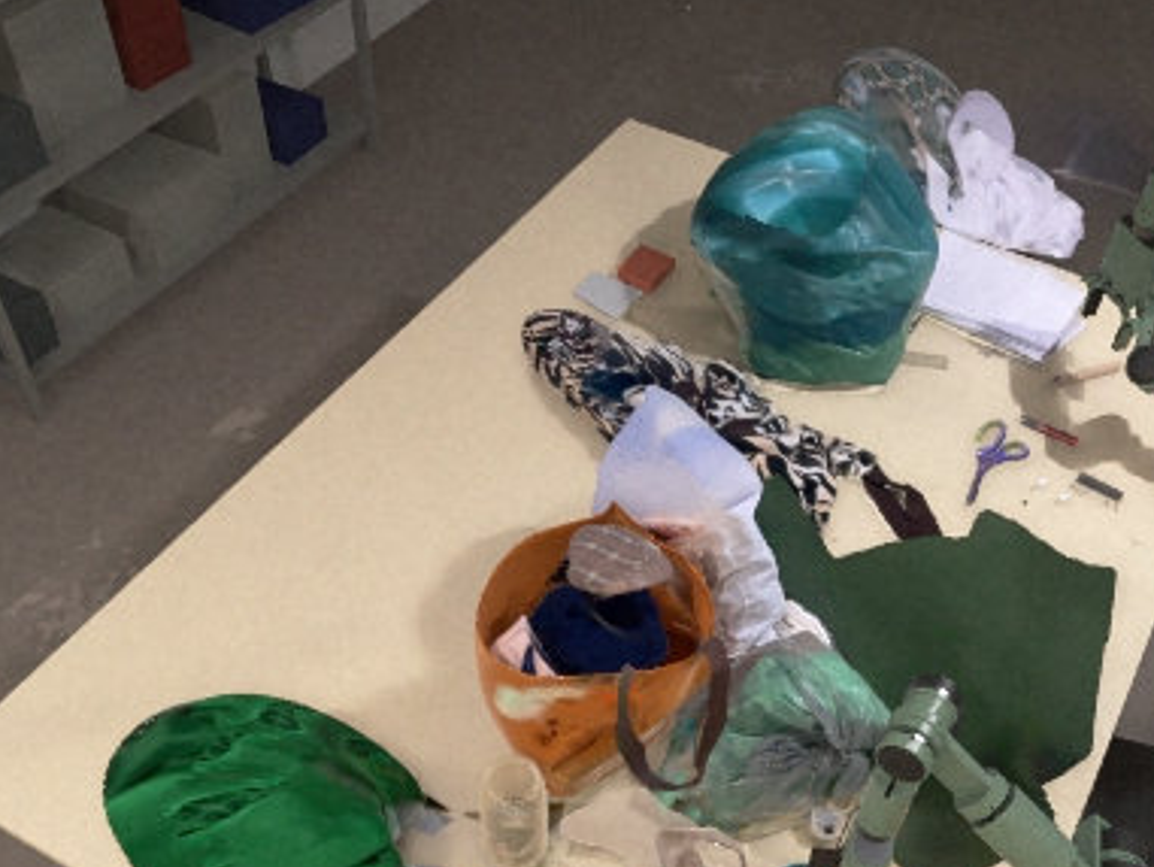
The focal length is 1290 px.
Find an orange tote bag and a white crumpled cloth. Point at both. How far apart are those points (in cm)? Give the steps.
Orange tote bag: at (537, 726), depth ≈ 150.5 cm
White crumpled cloth: at (979, 147), depth ≈ 259.0 cm
Difference in the image plane ≈ 133.5 cm
Depth difference = 259.0 - 150.5 = 108.5 cm
Total distance = √(difference in the image plane² + depth difference²) = √(133.5² + 108.5²) = 172.0 cm
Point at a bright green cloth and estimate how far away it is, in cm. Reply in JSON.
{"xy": [304, 826], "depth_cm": 150.3}
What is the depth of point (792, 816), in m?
1.638
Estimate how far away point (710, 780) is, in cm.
158.9
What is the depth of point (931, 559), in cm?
192.5
